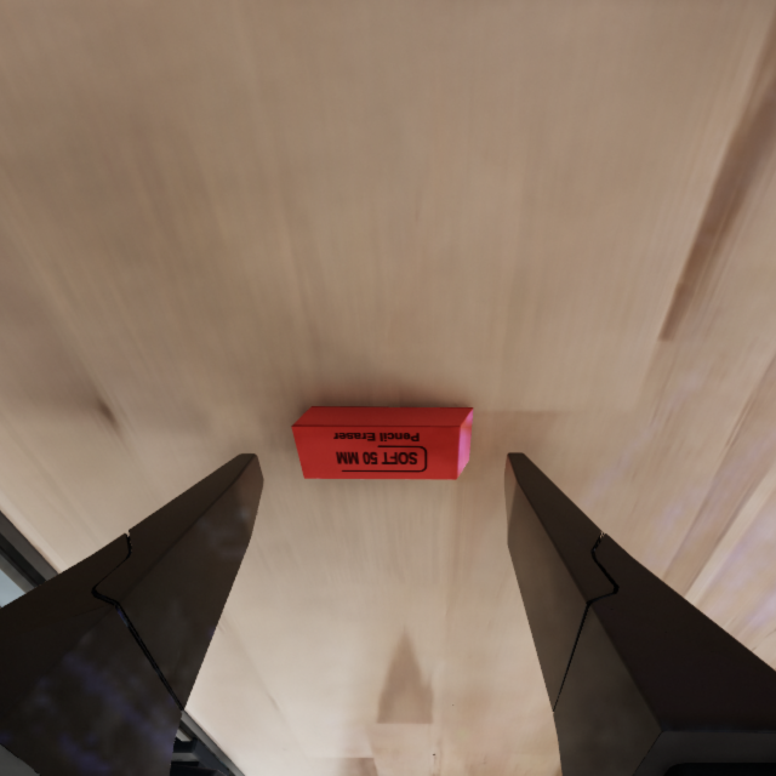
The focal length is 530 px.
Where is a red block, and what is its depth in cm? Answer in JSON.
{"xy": [334, 444], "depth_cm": 13.0}
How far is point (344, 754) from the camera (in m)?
0.340
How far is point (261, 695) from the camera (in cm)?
26.8
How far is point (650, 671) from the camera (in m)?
0.066
